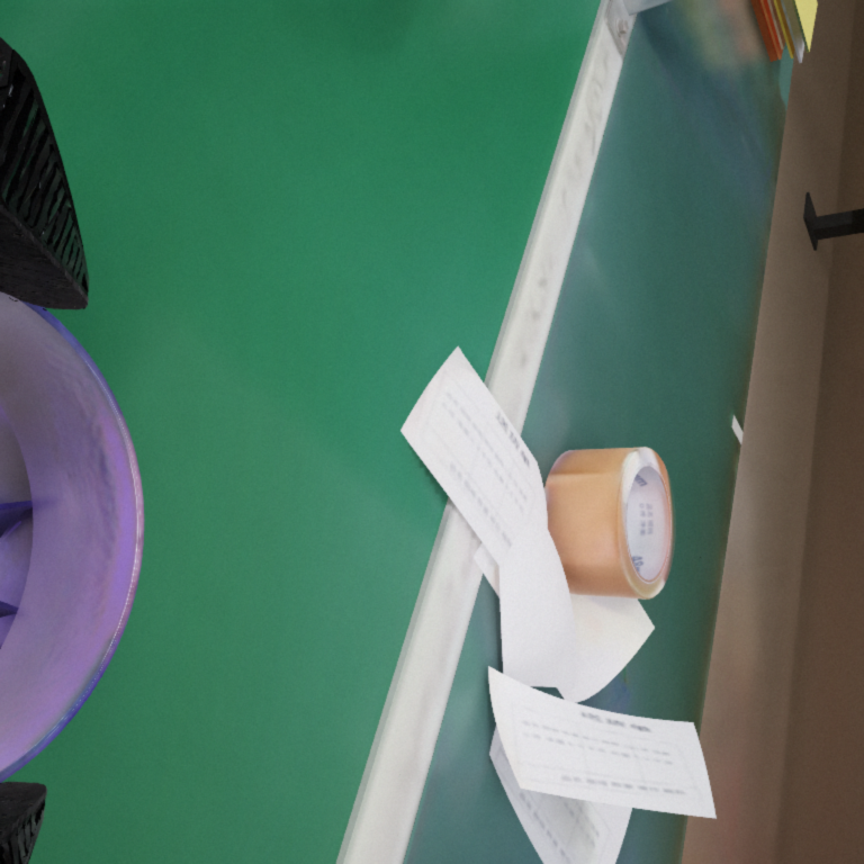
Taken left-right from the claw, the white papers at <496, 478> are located 8.4 cm right.
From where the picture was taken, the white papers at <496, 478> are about 54.8 cm away.
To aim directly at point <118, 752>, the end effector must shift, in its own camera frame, down.
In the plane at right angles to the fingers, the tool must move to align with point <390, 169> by 2.9 cm right and 20.7 cm up.
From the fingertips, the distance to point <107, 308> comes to 16.9 cm.
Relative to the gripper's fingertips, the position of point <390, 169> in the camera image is higher.
